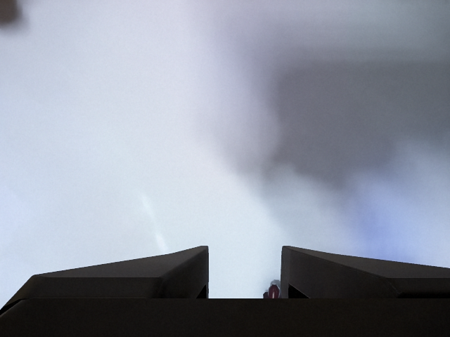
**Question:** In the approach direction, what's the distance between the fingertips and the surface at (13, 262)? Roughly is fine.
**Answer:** roughly 6 cm

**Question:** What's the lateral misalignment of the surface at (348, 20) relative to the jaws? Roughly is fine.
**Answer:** right 4 cm

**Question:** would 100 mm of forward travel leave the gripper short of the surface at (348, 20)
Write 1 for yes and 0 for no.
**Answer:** 0

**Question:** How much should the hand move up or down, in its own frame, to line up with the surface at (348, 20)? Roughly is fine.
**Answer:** up 8 cm

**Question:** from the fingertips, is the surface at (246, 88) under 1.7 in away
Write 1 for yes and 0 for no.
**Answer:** 0

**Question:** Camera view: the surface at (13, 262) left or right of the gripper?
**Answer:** left

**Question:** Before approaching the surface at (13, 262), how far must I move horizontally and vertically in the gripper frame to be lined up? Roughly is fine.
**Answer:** left 11 cm, down 3 cm

